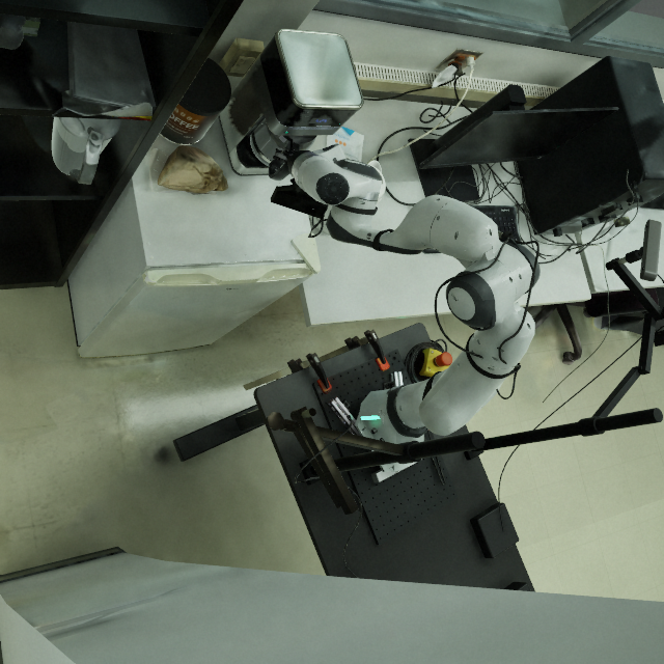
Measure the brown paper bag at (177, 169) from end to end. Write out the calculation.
Real size: about 18.3 cm
Edge pixels: (149, 168), (222, 171)
Size in the image = sqrt((222 - 149)^2 + (171 - 168)^2) = 73 px
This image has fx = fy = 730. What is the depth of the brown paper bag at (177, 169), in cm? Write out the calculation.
Depth = focal length * real size / size in the image = 730 * 18.3 / 73 = 183.0 cm
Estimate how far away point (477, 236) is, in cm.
139.4
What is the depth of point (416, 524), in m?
1.99
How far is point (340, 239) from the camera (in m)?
1.64
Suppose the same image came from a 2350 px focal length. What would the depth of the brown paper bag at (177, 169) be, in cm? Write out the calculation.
Depth = focal length * real size / size in the image = 2350 * 18.3 / 73 = 589.1 cm
